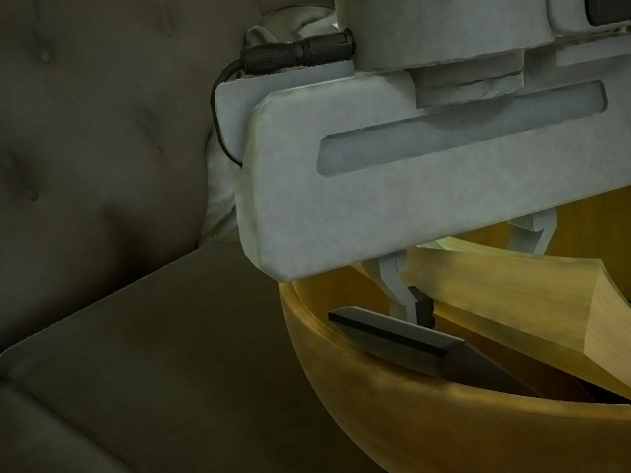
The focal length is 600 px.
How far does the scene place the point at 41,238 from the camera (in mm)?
578

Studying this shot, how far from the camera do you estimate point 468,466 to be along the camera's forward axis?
0.20 metres

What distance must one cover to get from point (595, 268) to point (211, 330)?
36.2 cm

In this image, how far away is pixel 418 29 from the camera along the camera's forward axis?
21.5 centimetres

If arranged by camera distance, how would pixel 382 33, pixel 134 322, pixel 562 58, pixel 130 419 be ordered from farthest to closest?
pixel 134 322 > pixel 130 419 > pixel 562 58 > pixel 382 33

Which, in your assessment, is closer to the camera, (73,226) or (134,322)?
(134,322)

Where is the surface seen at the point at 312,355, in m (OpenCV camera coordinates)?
(-0.001, 0.049, 0.248)

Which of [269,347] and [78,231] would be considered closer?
[269,347]

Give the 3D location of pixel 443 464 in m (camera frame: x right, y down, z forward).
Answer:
(0.045, 0.080, 0.211)

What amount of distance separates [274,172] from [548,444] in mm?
130

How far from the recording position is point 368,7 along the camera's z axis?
0.734 ft

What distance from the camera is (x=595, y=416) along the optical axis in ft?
0.58

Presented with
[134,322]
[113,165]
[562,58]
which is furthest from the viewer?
[113,165]

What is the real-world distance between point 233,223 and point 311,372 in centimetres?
43.5

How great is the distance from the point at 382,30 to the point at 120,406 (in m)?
0.33

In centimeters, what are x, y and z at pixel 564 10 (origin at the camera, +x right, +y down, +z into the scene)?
(9.5, -8.6, 22.8)

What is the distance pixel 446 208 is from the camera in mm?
254

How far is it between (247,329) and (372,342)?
0.30 m

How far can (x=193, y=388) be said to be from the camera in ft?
1.41

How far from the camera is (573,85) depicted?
26.6 cm

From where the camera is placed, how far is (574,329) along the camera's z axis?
0.19 m

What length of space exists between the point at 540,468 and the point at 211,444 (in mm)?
239

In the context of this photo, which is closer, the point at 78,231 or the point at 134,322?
the point at 134,322
